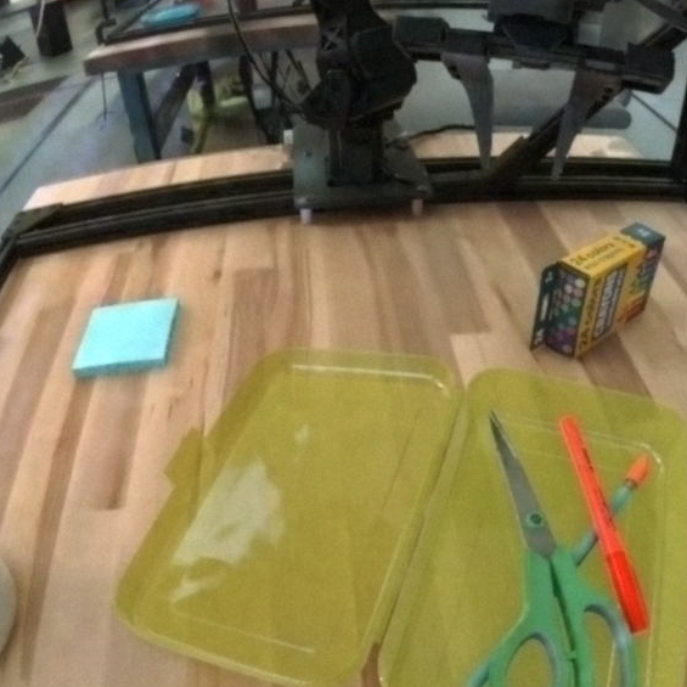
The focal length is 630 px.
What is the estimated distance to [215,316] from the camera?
500 mm

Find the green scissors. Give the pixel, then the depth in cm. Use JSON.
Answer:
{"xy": [536, 531], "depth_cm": 30.8}

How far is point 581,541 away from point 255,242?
397 millimetres

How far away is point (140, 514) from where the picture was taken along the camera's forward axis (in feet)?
1.170

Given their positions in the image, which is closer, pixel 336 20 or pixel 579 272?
pixel 579 272

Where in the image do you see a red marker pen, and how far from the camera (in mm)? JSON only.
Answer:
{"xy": [609, 530], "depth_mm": 304}

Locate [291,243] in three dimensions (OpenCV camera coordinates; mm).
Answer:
(-48, -92, 577)

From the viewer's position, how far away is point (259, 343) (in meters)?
0.470

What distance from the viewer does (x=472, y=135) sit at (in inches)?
29.97

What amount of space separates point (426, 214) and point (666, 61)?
30.2 centimetres

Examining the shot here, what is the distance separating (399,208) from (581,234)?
178 millimetres

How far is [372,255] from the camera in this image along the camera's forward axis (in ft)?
1.810

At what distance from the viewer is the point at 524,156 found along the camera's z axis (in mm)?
586

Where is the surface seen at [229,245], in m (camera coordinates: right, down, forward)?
(-0.106, -0.094, 0.584)

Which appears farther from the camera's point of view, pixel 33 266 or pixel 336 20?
pixel 33 266

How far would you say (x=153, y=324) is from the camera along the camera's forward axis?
481 millimetres

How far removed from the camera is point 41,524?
0.354 meters

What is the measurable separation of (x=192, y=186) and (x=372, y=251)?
22.2cm

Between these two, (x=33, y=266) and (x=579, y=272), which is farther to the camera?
(x=33, y=266)
